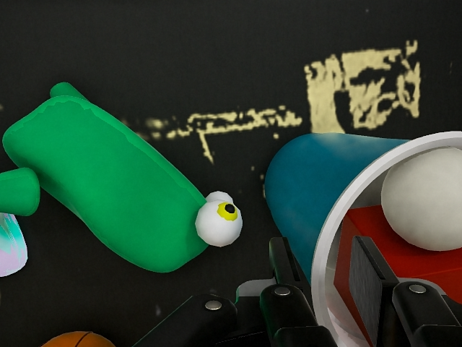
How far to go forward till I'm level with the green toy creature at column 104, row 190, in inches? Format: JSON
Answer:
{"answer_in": 1.7}
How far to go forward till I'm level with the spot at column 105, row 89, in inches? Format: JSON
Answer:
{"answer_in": 3.8}
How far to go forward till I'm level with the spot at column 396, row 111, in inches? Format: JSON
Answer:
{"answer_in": 5.3}
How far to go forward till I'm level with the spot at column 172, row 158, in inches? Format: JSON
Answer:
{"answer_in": 4.1}
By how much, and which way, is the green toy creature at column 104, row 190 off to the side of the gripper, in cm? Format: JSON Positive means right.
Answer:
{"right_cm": -9.0}
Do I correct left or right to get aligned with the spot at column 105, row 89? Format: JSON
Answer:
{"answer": "left"}
